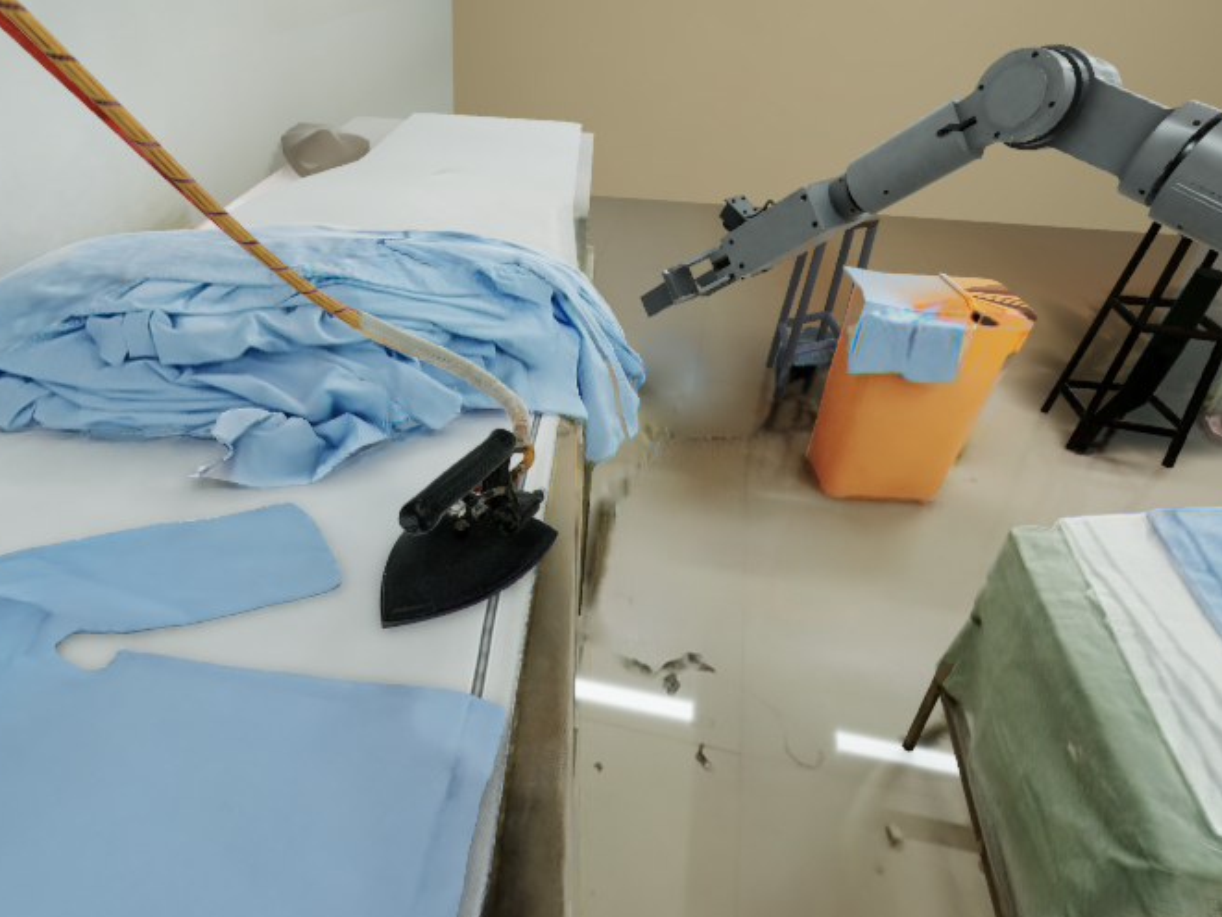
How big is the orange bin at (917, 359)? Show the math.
Real size ≈ 69.0 cm
Edges: (898, 500), (943, 273)
Apparent size = √((943 - 898)² + (500 - 273)²) = 231 px
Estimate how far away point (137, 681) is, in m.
0.609
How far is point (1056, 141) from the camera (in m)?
0.528
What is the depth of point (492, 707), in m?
0.605
